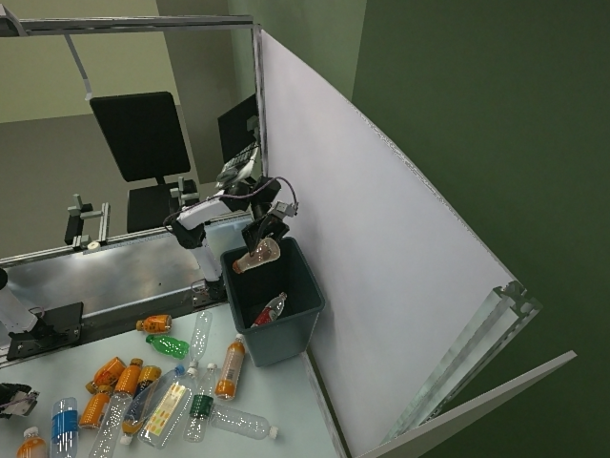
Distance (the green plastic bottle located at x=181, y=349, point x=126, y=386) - 190 mm.
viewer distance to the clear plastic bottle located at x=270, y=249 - 833 mm.
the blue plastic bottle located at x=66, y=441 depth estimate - 886 mm.
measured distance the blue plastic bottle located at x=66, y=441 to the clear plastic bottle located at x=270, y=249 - 824 mm.
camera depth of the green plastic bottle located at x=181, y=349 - 1094 mm.
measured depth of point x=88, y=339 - 1161 mm.
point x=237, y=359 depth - 1079 mm.
